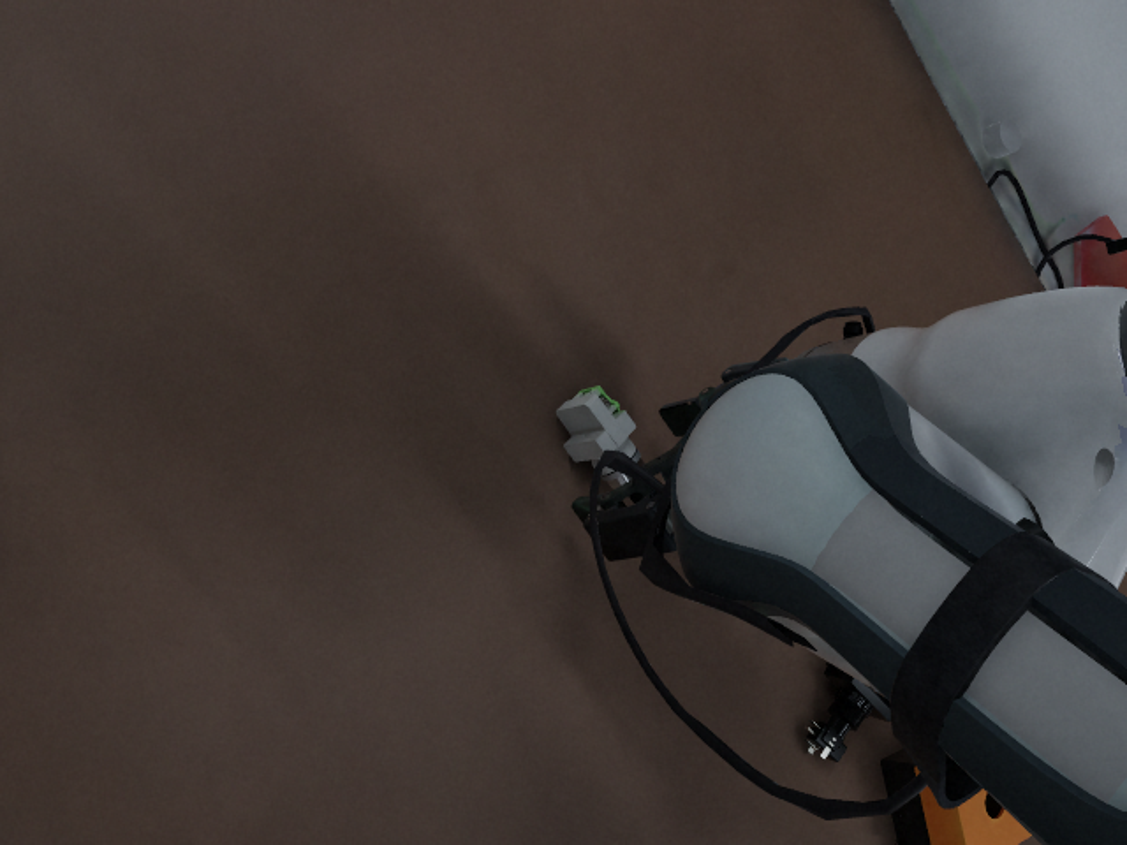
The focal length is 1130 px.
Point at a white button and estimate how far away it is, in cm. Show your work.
Pixel: (590, 435)
Edges: (570, 437), (633, 422)
Span in the image = √((633 - 570)² + (437 - 422)²) = 65 px
Real span ≈ 4.2 cm
Distance from the camera = focal length · real span / span in the image = 1130 · 4.2 / 65 = 73.0 cm
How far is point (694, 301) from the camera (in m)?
0.787
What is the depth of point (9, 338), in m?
0.552
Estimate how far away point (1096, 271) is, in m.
1.057
